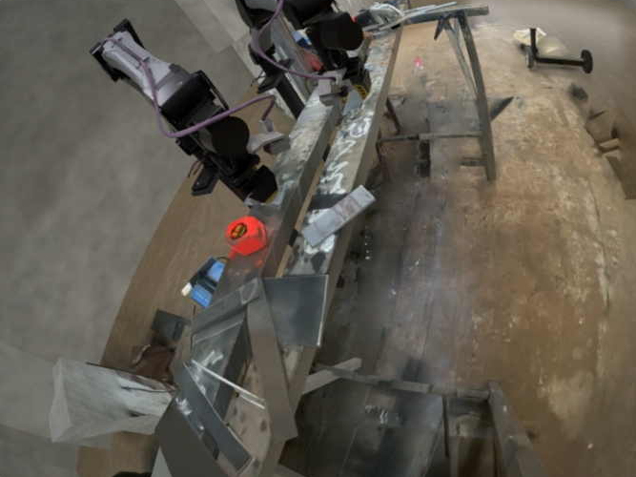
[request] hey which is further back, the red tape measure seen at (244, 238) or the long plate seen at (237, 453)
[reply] The red tape measure.
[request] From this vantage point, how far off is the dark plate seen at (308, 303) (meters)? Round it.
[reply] 0.37 m.
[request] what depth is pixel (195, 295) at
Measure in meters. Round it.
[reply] 1.35 m.
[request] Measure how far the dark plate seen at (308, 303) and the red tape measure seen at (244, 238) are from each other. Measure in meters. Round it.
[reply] 0.16 m.
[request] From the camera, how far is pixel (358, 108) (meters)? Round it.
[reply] 0.56 m.
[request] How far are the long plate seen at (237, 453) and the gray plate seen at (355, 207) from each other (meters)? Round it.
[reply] 0.40 m.
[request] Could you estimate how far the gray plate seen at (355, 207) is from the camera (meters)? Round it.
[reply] 0.42 m.
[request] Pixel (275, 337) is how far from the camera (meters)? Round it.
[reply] 0.36 m.
